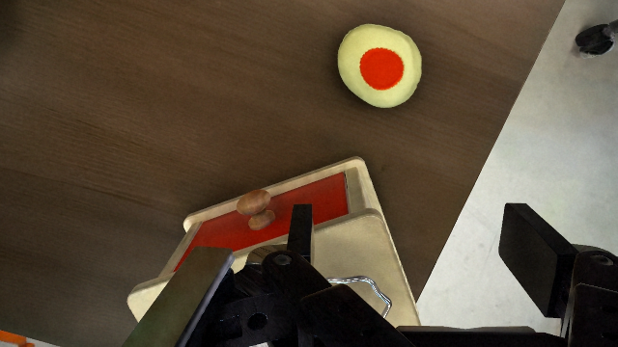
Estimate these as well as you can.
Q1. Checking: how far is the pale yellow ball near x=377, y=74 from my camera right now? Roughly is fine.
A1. 27 centimetres.

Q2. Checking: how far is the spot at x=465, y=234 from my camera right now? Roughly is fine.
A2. 113 centimetres.

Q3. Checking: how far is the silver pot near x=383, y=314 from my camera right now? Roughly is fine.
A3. 21 centimetres.

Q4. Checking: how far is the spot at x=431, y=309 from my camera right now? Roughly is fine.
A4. 121 centimetres.

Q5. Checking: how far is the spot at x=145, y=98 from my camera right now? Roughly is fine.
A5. 31 centimetres.

